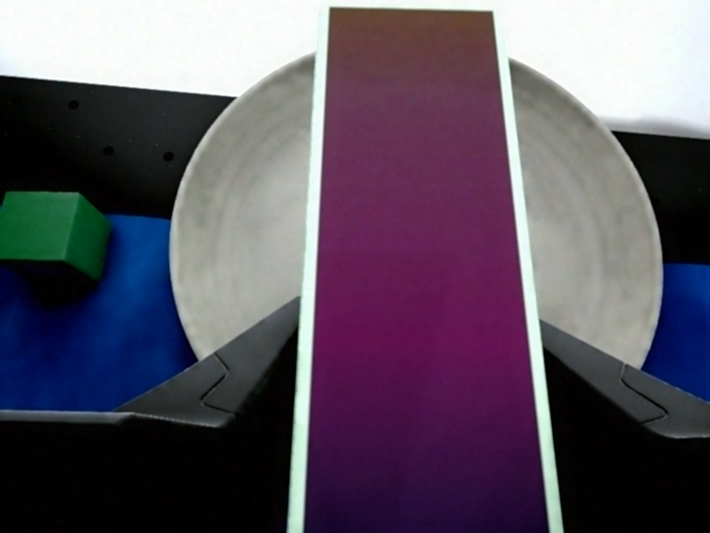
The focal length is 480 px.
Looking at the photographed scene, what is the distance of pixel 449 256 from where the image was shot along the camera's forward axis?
79 millimetres

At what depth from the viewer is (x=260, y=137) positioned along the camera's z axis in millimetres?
230

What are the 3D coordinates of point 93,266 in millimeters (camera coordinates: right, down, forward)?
(-112, 0, 208)

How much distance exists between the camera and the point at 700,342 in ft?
0.691

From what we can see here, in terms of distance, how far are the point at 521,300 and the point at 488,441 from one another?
22mm

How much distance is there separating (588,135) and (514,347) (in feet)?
0.604

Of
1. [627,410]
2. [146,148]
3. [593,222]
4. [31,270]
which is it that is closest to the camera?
[627,410]

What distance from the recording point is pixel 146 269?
0.217m

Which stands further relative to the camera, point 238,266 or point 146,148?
point 146,148

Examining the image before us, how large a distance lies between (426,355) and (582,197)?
185 millimetres

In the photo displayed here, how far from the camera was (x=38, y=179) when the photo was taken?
234 mm

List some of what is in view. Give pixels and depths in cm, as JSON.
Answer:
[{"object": "green cube", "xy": [82, 232], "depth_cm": 19.9}]

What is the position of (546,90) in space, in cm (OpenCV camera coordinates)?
(9.0, -8.3, 22.6)

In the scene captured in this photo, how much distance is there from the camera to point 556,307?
0.211 meters

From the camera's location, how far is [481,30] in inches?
3.77

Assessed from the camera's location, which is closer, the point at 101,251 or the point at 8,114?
the point at 101,251

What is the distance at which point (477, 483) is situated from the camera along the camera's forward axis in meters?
0.067
